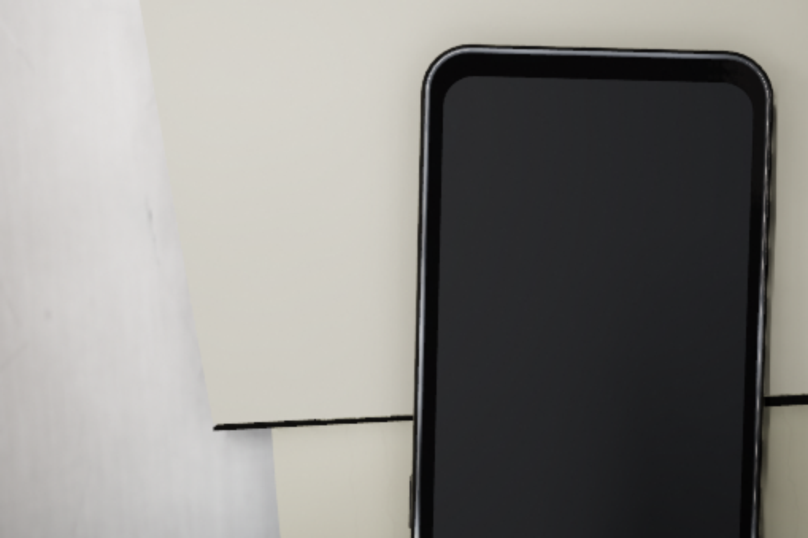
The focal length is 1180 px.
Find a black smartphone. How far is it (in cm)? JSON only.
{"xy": [605, 464], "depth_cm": 26.2}
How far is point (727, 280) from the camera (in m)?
0.26
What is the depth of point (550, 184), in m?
0.26
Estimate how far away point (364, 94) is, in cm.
26.9
